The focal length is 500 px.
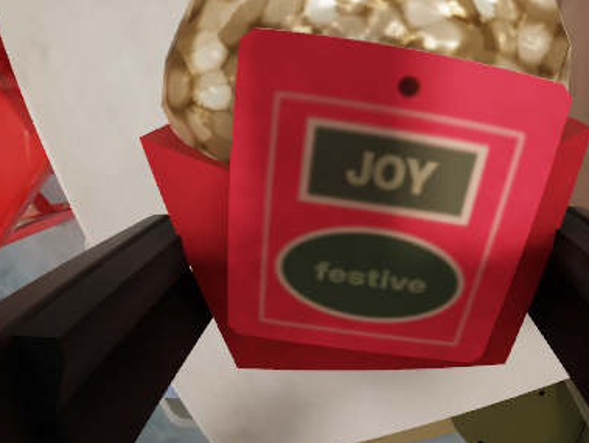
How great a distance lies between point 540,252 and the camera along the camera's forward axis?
80 mm

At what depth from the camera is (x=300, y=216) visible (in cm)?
8.0

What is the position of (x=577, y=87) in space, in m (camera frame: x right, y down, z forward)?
(0.170, -0.086, 0.262)

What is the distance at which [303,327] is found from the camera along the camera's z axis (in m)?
0.091

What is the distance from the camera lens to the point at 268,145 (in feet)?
0.248

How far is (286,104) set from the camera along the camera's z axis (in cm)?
7.2

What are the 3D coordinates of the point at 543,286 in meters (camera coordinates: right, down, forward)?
(0.049, 0.013, 0.090)

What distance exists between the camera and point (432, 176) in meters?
0.074

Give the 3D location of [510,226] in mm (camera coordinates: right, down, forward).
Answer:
(35, 0, 76)

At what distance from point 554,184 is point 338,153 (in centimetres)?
3.6

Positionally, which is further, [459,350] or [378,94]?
[459,350]

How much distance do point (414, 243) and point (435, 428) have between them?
1360 mm

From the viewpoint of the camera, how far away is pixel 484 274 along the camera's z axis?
0.081 metres

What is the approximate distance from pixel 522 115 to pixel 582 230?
25mm

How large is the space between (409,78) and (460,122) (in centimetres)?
1.0

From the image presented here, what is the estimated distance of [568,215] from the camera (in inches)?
3.39

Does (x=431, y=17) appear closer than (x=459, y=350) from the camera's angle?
Yes

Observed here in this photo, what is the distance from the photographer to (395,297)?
0.086 metres

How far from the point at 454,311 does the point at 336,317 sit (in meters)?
0.022
